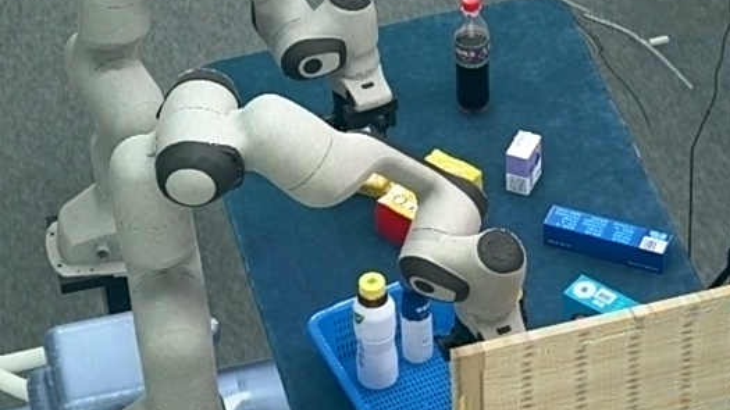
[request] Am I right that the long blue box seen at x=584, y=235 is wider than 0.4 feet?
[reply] No.
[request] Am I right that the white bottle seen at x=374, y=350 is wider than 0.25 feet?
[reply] No.
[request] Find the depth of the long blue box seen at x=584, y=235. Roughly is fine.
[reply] 14 feet.
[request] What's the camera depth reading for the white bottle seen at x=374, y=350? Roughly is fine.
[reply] 13 feet.
